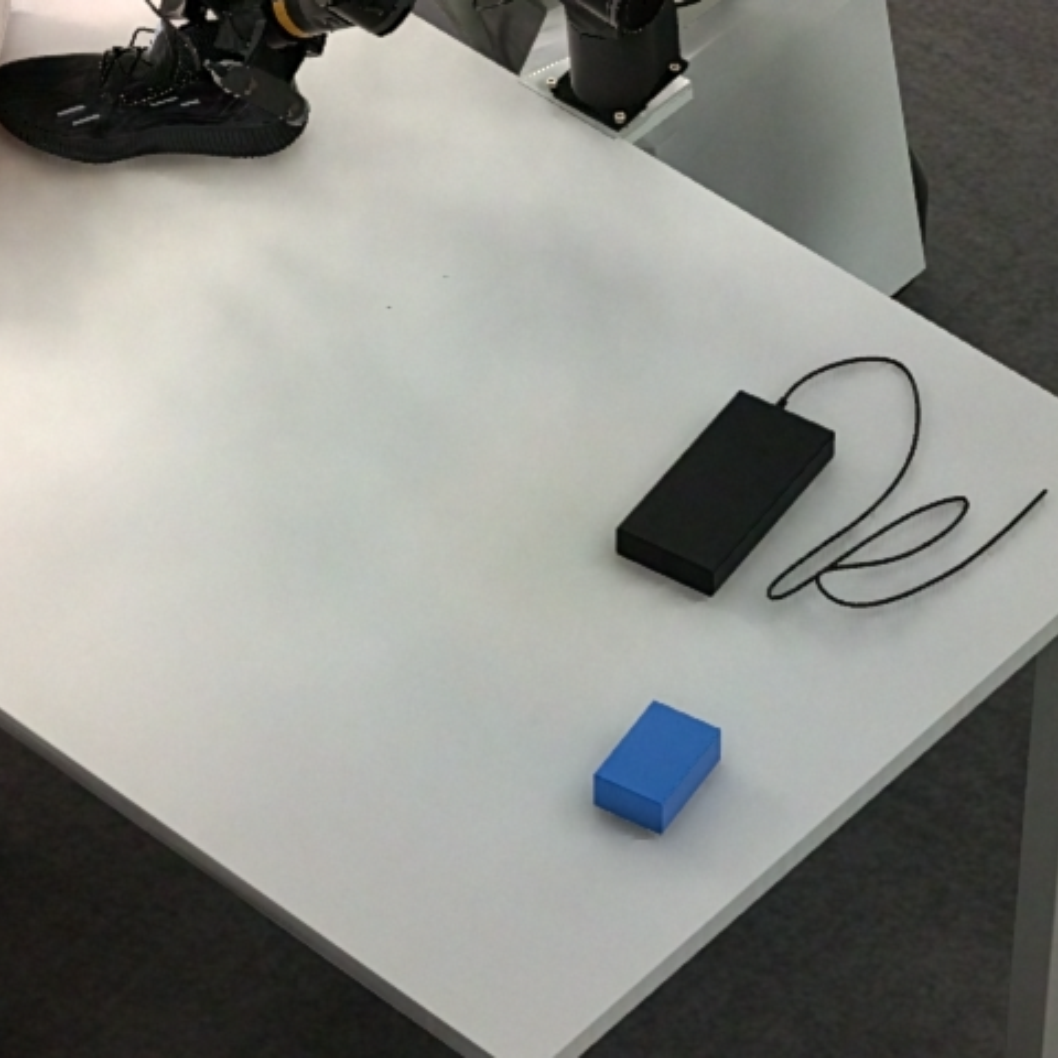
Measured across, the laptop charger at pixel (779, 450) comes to 0.1 m.
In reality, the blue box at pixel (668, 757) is 0.1 m wide.
